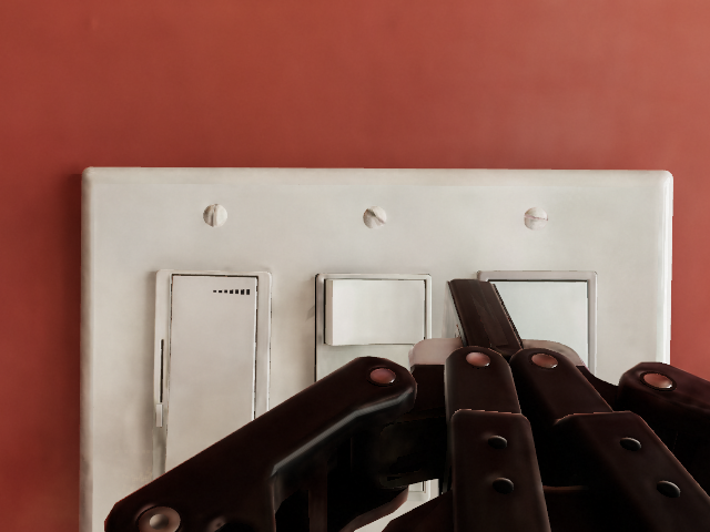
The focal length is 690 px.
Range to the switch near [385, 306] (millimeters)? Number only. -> 194
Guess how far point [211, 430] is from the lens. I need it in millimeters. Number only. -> 191
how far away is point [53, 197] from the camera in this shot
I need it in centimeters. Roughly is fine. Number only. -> 20
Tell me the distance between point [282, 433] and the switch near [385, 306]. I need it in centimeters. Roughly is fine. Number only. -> 9
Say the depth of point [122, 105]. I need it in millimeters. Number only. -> 202
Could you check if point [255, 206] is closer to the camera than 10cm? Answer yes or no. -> No
